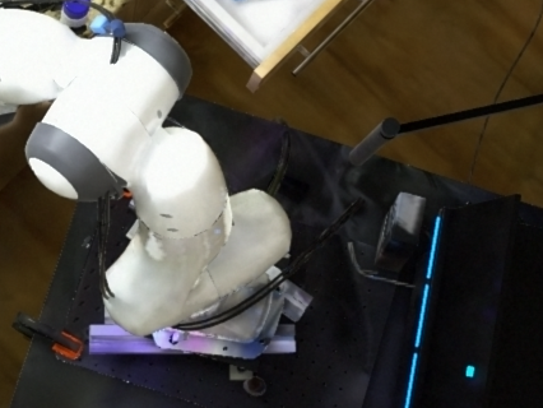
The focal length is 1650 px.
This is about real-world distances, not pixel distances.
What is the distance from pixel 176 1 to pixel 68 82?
4.103 ft

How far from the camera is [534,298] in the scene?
7.832ft

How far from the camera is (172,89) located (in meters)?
1.821

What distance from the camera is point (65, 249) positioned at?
2.465 meters

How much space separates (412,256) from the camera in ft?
8.295

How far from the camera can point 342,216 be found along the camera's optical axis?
248.3 cm

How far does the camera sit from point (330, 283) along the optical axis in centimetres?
249.4

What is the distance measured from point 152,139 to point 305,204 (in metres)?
0.731

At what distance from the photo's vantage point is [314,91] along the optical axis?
3282 millimetres

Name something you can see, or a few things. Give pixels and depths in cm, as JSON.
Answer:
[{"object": "drawer", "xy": [277, 21], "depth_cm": 256.0}]

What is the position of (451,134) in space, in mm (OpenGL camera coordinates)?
(359, 139, -3303)

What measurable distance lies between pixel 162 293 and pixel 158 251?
0.083 meters

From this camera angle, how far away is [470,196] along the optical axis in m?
2.553

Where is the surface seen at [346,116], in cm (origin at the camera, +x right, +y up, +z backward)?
(14.8, 17.4, -328.3)
